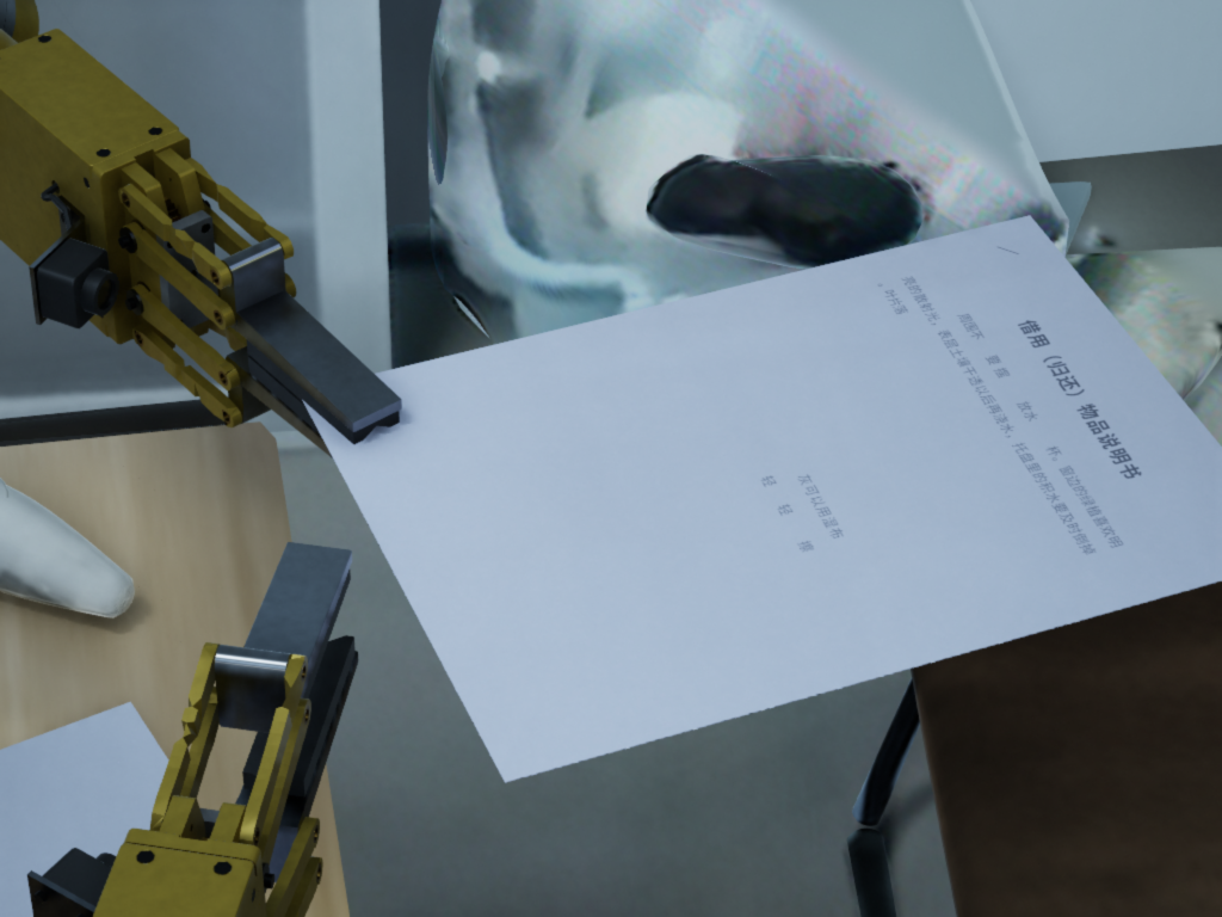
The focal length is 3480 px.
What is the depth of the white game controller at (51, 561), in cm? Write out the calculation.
Real size ~ 3.9 cm
Endpoints: (26, 599), (73, 529)
Size in the image = sqrt((73 - 26)**2 + (599 - 529)**2) = 84 px
Distance = focal length * real size / size in the image = 3480 * 3.9 / 84 = 161.6 cm
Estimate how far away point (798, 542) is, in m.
1.201
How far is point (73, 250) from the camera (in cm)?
130.4
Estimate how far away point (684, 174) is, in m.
2.664
